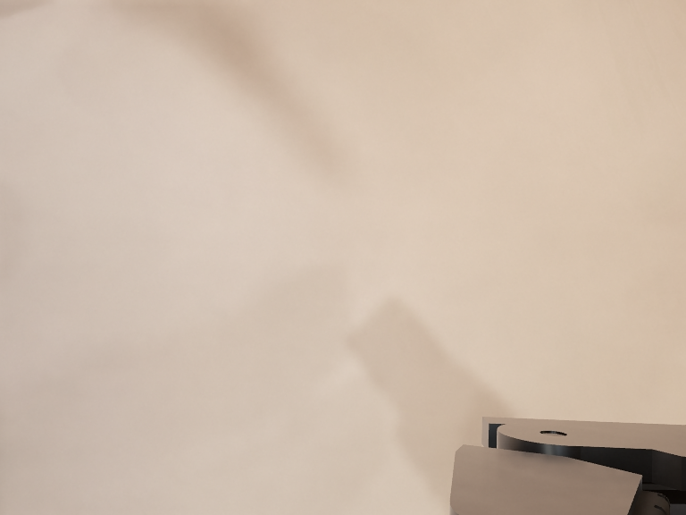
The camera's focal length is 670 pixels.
**The spot at (85, 115) is how far from the camera?**
About 16 centimeters from the camera.

**i need the depth for the spot at (565, 37)**
25 centimeters, roughly.

**Estimate depth: the spot at (126, 421).**
I'd estimate 16 centimeters.

**How far does the spot at (614, 80) lie from the point of view of this shot?**
Roughly 26 centimeters from the viewpoint.

**Which is closest to the camera between the spot at (609, 384) and the spot at (353, 12)?**
The closer one is the spot at (353, 12).

**The spot at (619, 176) — depth?**
25 centimeters from the camera.

